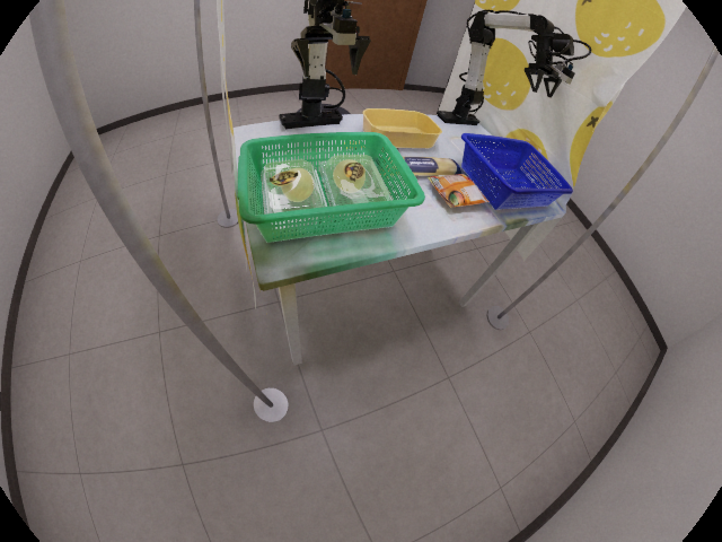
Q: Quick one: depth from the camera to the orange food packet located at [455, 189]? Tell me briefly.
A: 693 mm, roughly.
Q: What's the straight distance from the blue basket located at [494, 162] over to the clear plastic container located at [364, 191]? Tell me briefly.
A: Estimated: 563 mm.
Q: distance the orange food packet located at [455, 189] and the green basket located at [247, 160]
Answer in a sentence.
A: The distance is about 499 mm.
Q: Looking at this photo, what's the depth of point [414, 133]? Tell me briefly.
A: 774 mm or so.
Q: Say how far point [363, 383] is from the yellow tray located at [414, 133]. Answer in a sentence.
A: It comes to 954 mm.
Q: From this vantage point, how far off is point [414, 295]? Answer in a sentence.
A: I'd say 1425 mm.
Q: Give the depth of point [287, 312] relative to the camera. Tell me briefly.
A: Maybe 718 mm.
